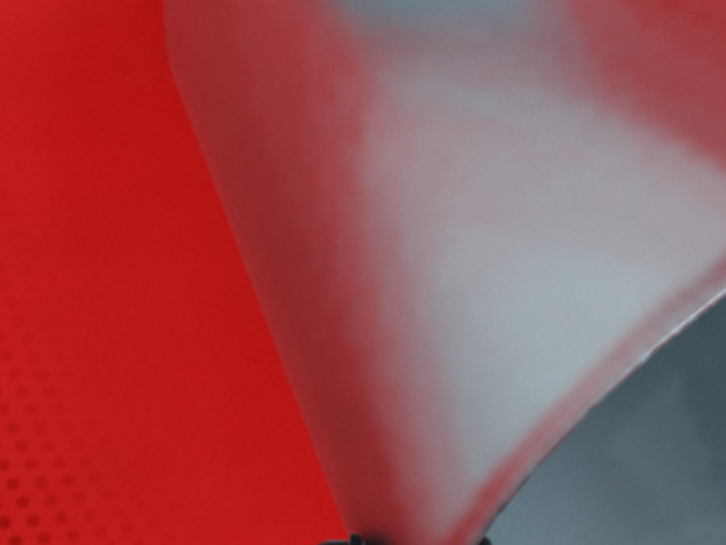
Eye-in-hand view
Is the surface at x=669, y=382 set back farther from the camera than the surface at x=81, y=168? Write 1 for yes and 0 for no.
0

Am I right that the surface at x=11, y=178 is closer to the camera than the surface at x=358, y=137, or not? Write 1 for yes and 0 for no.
0

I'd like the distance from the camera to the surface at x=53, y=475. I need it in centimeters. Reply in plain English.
The depth of the surface at x=53, y=475 is 24.3 cm.

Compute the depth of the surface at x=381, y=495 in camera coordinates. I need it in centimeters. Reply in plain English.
The surface at x=381, y=495 is at a depth of 12.3 cm.

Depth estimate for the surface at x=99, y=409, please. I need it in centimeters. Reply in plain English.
From the lens, the surface at x=99, y=409 is about 25.4 cm away.

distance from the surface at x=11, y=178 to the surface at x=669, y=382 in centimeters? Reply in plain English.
Taking depth into account, the surface at x=11, y=178 and the surface at x=669, y=382 are 14.9 cm apart.

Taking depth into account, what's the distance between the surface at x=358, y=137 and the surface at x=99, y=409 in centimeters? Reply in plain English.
The estimated distance from the surface at x=99, y=409 to the surface at x=358, y=137 is 13.9 cm.

